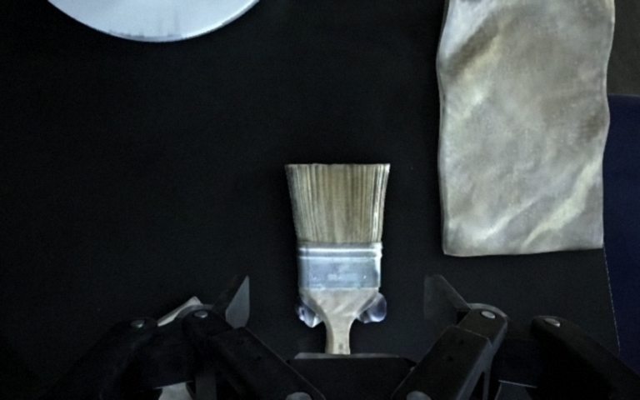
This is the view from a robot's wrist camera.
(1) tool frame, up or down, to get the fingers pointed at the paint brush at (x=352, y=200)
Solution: up
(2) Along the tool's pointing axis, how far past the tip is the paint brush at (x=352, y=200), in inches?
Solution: 1.7 in
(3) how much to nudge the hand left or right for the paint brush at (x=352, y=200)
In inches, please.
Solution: 0.5 in right
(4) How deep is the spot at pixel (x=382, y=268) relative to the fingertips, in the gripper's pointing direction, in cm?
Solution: 5.8 cm
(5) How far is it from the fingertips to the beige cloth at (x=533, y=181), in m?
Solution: 0.151 m
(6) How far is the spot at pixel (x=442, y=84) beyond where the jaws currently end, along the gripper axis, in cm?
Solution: 5.0 cm
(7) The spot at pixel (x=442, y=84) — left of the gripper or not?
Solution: no
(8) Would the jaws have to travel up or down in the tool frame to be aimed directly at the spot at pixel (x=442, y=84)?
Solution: up
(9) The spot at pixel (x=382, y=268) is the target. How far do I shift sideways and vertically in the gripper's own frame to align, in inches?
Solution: 1.4 in right, then 0.5 in down
